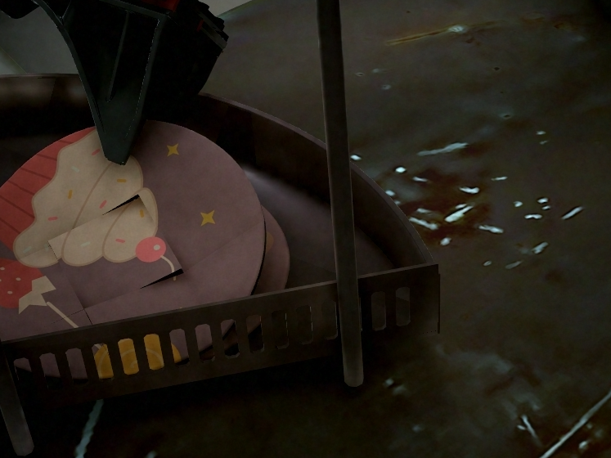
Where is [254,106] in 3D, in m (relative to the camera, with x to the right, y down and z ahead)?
(-0.033, -0.079, 0.832)

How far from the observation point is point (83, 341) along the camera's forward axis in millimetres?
582

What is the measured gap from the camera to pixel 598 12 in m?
0.913

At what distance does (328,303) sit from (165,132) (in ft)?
0.425

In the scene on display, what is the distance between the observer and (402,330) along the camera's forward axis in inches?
24.39

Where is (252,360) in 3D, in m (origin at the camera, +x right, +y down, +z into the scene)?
(-0.025, 0.062, 0.611)

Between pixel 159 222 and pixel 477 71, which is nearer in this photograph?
pixel 159 222

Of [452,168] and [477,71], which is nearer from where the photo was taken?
[452,168]

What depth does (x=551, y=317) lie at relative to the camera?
0.673 meters

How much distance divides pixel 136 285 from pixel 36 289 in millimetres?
51

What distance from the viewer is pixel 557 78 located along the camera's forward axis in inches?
33.43

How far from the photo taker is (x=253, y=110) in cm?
71.4

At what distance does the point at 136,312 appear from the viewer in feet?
2.074

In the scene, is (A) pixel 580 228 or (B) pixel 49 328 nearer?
(B) pixel 49 328

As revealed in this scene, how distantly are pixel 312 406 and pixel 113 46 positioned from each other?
220mm

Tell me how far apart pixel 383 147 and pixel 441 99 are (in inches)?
2.57

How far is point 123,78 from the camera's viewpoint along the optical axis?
678 mm

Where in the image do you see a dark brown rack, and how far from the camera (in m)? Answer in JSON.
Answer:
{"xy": [372, 301], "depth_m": 0.643}
